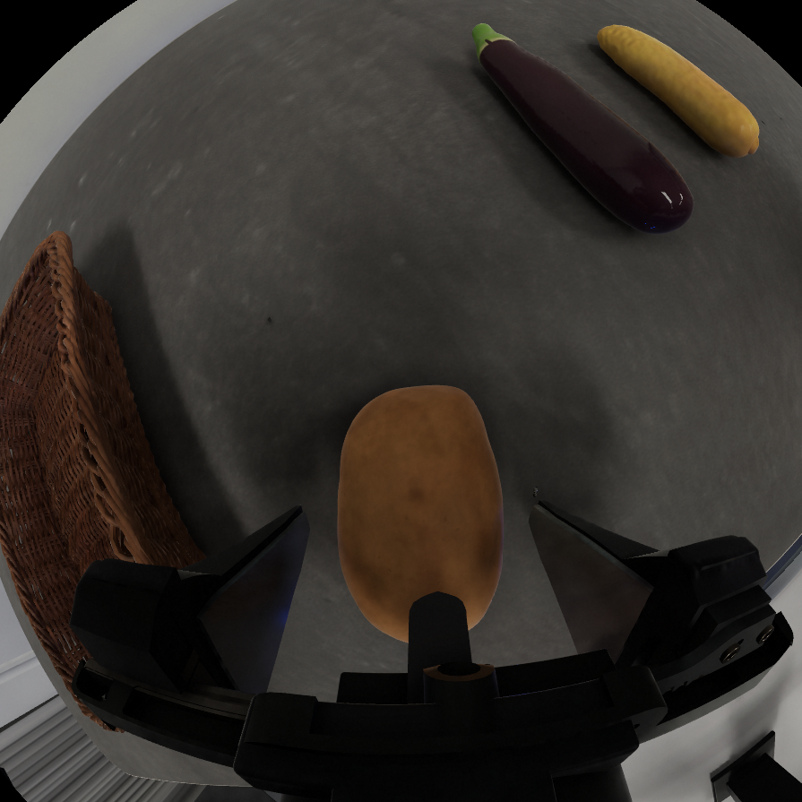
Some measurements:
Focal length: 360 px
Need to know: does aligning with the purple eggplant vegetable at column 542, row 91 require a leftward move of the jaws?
no
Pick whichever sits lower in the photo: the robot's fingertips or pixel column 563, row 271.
In the photo, the robot's fingertips appear lower than pixel column 563, row 271.
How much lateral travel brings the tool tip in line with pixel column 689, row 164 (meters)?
Probably 0.162 meters to the right.
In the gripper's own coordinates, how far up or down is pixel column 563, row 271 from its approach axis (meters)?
Shift 0.093 meters up.
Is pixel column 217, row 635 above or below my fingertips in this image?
In the image, pixel column 217, row 635 is below the fingertips.
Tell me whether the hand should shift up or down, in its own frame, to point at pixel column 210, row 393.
You'd move up.
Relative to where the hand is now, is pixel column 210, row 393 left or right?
From what I can see, left.
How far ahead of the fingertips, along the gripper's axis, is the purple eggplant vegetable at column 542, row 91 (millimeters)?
Around 47 millimeters forward.
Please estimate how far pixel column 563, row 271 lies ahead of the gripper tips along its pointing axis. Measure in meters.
I'd say 0.044 meters.
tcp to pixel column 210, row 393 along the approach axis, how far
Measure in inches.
About 2.0 inches.
